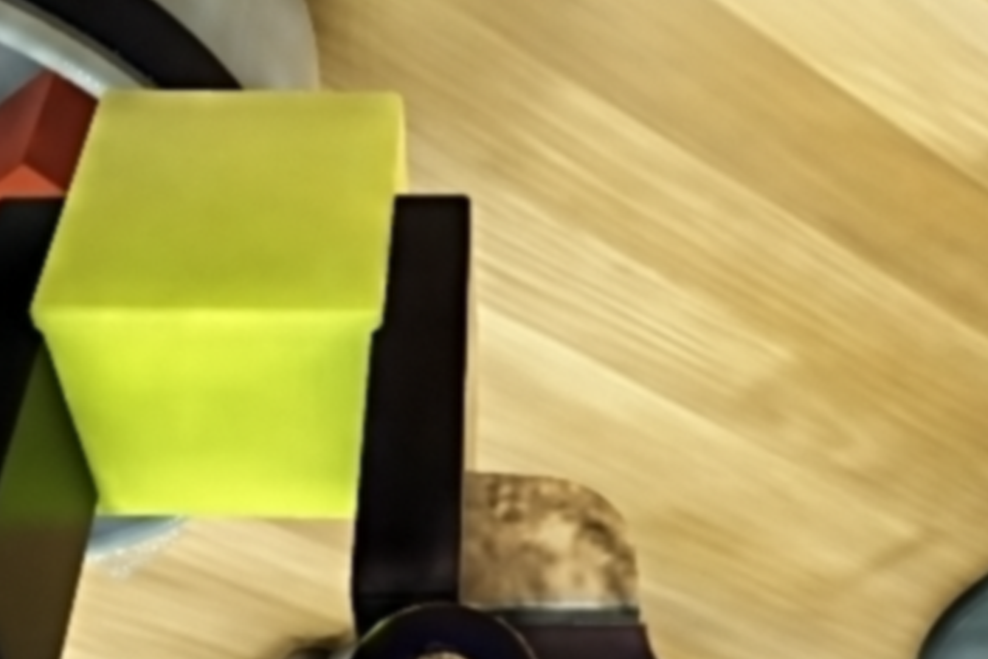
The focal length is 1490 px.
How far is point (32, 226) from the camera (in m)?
0.118
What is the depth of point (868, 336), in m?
0.289
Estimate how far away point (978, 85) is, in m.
0.244
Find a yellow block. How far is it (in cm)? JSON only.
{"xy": [212, 243], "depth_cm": 11.4}
